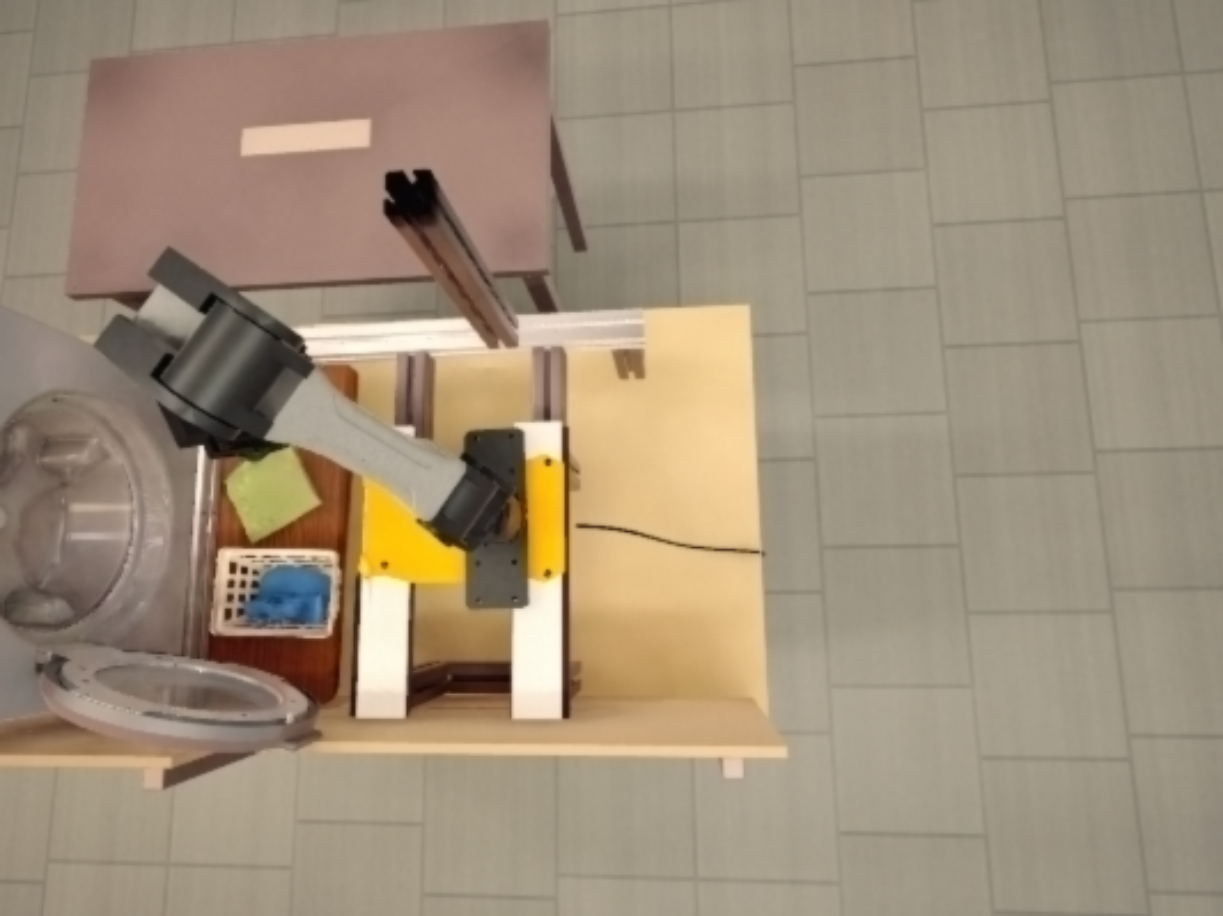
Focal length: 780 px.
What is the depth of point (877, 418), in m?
1.808
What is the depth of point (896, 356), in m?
1.827
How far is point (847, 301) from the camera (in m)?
1.862
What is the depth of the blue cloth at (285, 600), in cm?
97.9
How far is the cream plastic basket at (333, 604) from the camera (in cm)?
92.3
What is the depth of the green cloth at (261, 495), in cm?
103.0
